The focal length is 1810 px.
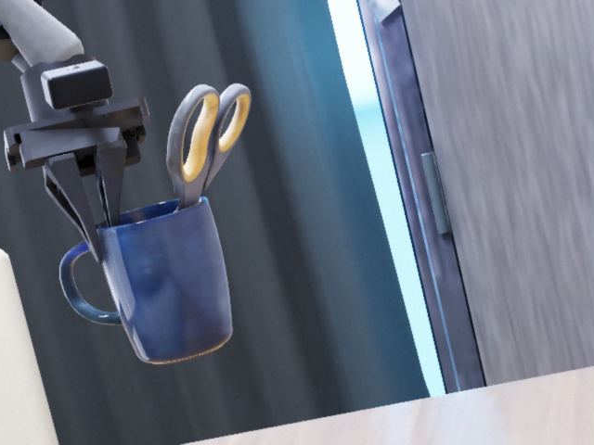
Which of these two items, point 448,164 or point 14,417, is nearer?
point 14,417

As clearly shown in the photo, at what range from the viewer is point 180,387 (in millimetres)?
2885

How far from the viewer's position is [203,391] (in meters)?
2.86

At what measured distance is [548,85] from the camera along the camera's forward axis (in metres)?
2.75

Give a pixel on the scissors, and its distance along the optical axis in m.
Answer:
(190, 185), 1.260 m

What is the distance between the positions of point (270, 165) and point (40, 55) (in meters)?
1.51

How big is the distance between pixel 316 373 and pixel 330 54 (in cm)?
49.9

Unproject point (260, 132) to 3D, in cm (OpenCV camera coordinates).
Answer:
(-5.6, -13.9, 278.1)

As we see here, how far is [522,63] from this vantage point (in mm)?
2749

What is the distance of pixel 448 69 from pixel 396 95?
0.09 m

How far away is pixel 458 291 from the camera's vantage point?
2837 mm

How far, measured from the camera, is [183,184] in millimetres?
1251

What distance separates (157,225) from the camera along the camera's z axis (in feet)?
4.11

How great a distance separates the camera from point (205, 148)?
49.39 inches

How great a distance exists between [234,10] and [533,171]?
520 millimetres

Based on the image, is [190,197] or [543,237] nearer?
[190,197]

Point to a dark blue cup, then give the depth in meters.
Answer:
[183,267], 1.258 meters

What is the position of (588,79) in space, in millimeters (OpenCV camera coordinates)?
(442, -217, 2738)

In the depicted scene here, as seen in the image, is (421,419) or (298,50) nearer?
(421,419)
